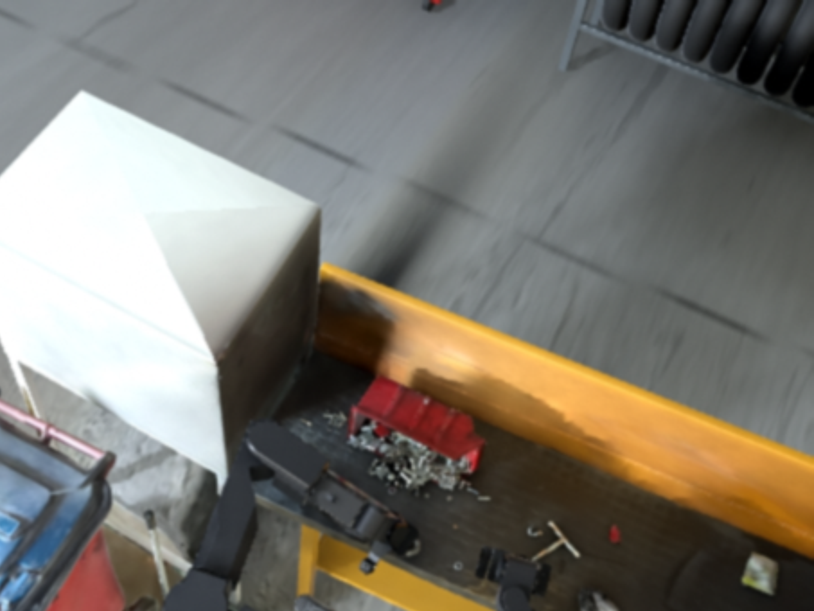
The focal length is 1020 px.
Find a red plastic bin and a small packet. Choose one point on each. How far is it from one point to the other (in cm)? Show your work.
Red plastic bin: pixel (396, 398), depth ≈ 233.7 cm
Small packet: pixel (757, 563), depth ≈ 229.1 cm
Difference in the image plane ≈ 89.2 cm
Depth difference = 233.7 - 229.1 = 4.6 cm
Distance = √(difference in the image plane² + depth difference²) = √(89.2² + 4.6²) = 89.3 cm
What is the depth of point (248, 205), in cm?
235.0
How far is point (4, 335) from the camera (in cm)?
258.2
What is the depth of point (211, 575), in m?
1.867
